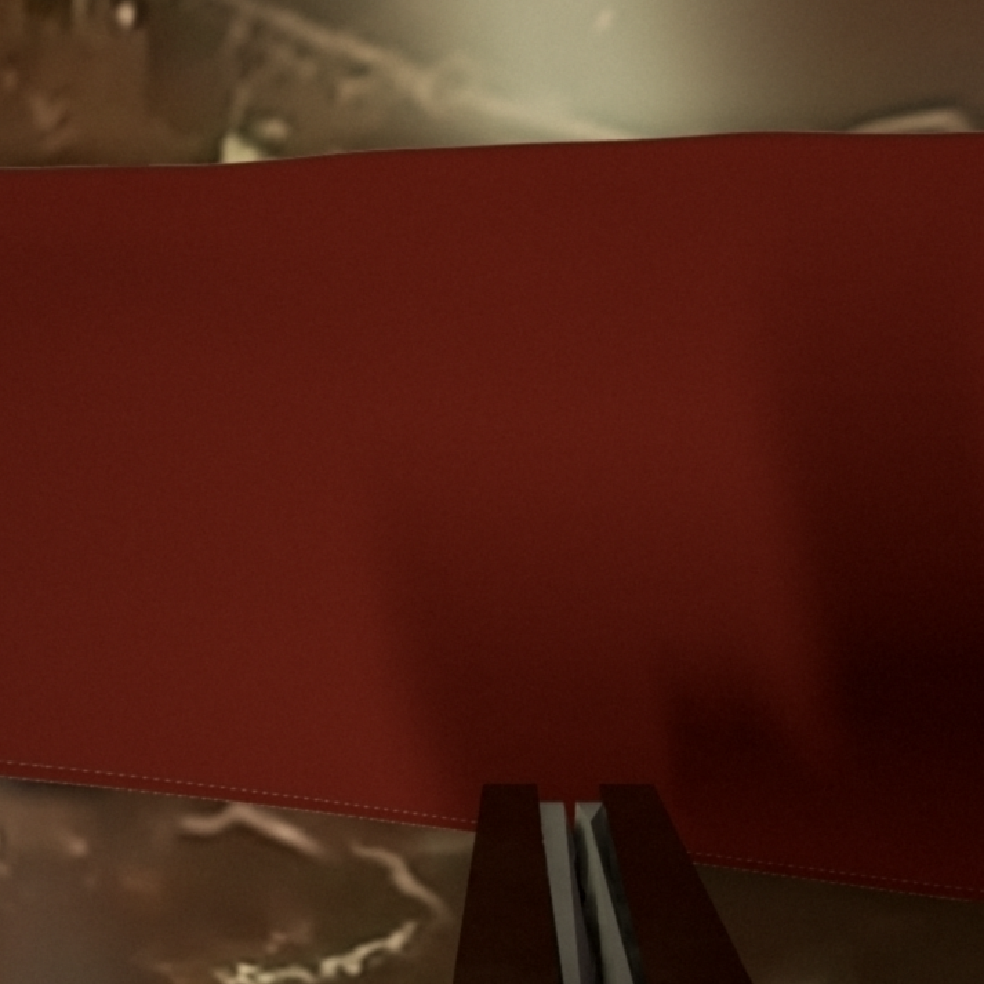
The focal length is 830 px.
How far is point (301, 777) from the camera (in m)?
0.168
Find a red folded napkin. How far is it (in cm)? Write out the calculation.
Pixel: (483, 420)
Opposite edges: (448, 146), (448, 829)
Span in pixels = 829 - 146 = 683 px
Real span ≈ 12.5 cm
Depth = focal length · real span / span in pixels = 830 · 12.5 / 683 = 15.2 cm
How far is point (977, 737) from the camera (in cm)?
13.6
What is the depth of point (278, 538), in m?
0.156
